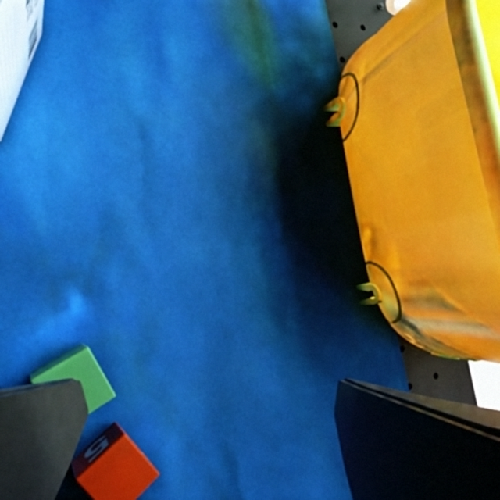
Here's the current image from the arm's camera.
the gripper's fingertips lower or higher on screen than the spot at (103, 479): Higher
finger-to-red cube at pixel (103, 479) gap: 153 mm
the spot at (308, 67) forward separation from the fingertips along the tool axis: 301 mm
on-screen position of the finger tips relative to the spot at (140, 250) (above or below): Below
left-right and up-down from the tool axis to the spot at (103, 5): Left by 84 mm and up by 72 mm
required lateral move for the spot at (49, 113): Left
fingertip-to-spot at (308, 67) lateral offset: Right by 55 mm
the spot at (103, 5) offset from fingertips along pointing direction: 250 mm
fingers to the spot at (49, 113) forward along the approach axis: 192 mm
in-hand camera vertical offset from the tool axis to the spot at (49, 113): Up by 18 mm
